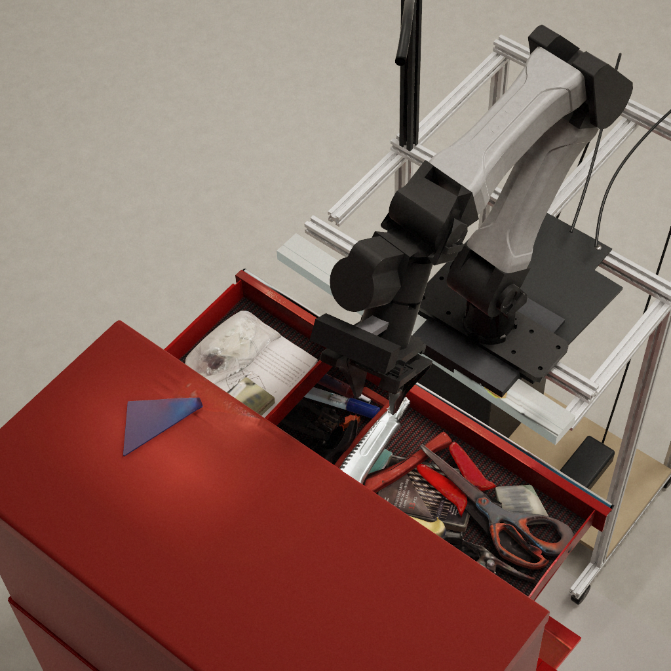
Input: Straight-line distance, the flat blue-purple wedge at [146, 422] to the clear plastic bag at [245, 343]?
Output: 0.7ft
Input: Who is nearer to the camera, pixel [8, 272] or the clear plastic bag at [245, 343]?
Output: The clear plastic bag at [245, 343]
Input: The flat blue-purple wedge at [146, 422] is how far from the camera?
Output: 5.0ft
Input: Please verify whether the lens is less than 3ft from pixel [284, 639].
Output: No
